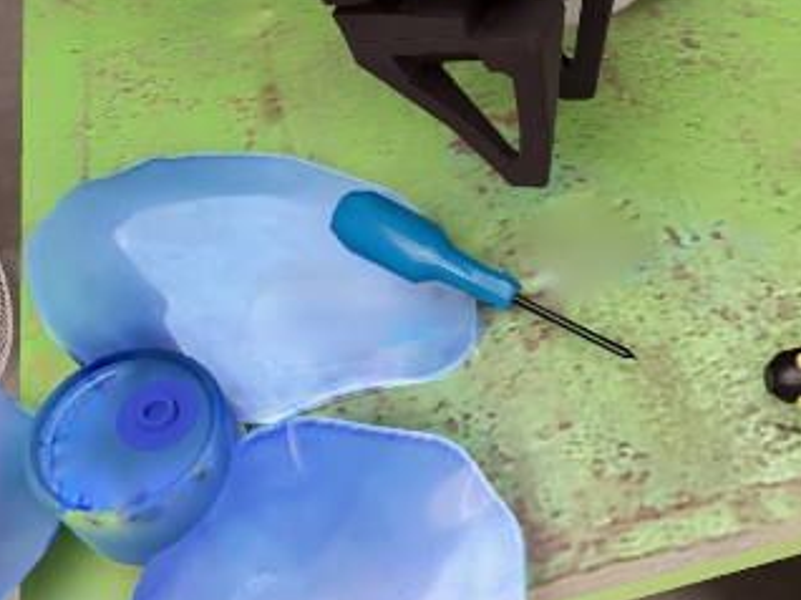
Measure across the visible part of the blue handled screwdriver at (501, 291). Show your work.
Actual size ~ 15.0 cm
Opposite edges: (335, 208), (636, 358)
Size in pixels = sqrt((636 - 335)**2 + (358 - 208)**2) = 336 px
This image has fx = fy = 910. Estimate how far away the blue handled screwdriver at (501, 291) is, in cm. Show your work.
Depth = focal length * actual size / size in pixels = 910 * 15.0 / 336 = 40.6 cm
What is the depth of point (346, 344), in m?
0.405
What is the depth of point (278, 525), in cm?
33.7
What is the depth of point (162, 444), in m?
0.338
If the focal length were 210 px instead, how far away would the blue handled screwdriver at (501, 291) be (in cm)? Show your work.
Depth = focal length * actual size / size in pixels = 210 * 15.0 / 336 = 9.4 cm
